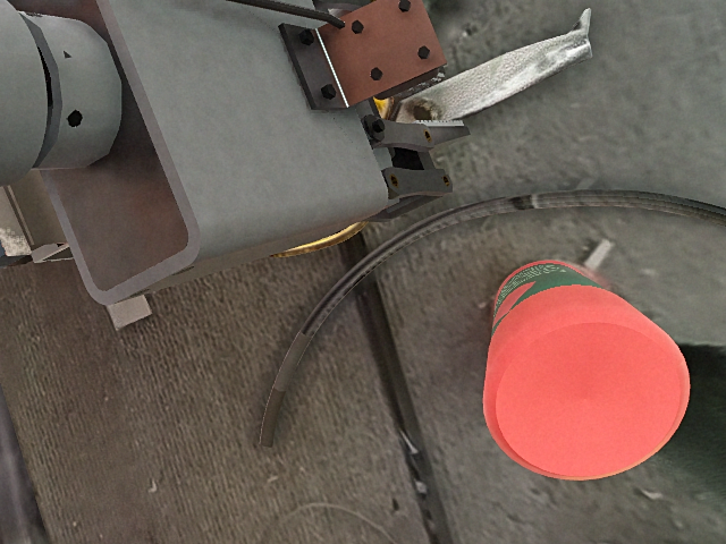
Prompt: how far between the spot at pixel (304, 69) and the curved grey strip near (555, 196)
Reply in plain English.
Response: The distance is about 183 millimetres.

Prompt: the curved grey strip near (555, 196) vs the spot at pixel (442, 188), which is further away
Reply in plain English.
Response: I'd go with the curved grey strip near (555, 196).

Prompt: Would you say the spot at pixel (116, 121) sits under 100 millimetres away from the camera?
Response: No.

Prompt: Check whether the spot at pixel (304, 69) lies at a greater depth than the spot at pixel (490, 419).
Response: Yes.

Prompt: Find the distance between the spot at pixel (319, 177) and the camera. Reply in plain English.
Response: Estimated at 192 millimetres.

Prompt: Tell me if the spot at pixel (383, 23) is beyond 400 millimetres from the camera.
Response: No.

Prompt: Please report the distance between the lens and the spot at pixel (556, 467). Reply in plain English.
Response: Looks like 155 millimetres.

Prompt: Say how far the spot at pixel (116, 121) is from the spot at pixel (383, 23). Reply in plain English.
Response: About 96 millimetres.

